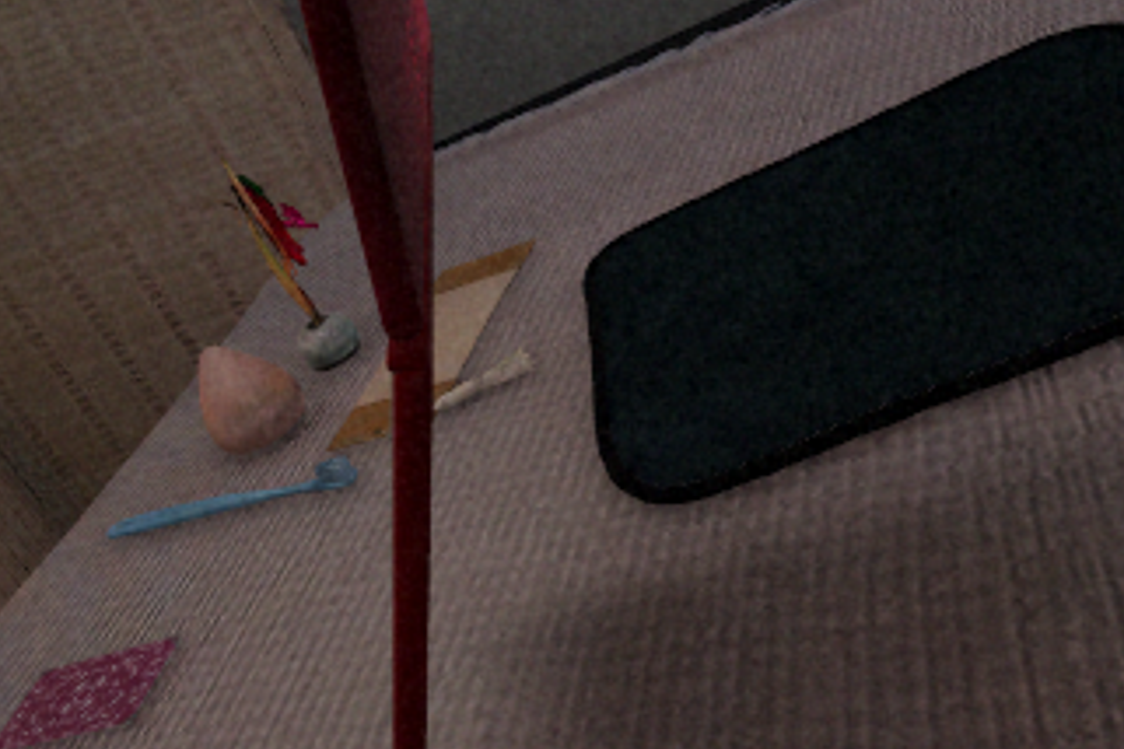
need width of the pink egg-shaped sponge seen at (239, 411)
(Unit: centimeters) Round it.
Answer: approximately 6 centimeters
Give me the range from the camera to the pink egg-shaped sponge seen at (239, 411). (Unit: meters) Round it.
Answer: approximately 0.71 meters
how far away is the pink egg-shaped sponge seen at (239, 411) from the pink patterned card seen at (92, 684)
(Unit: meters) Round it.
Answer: approximately 0.20 meters
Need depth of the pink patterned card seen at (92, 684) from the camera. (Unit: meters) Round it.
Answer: approximately 0.58 meters
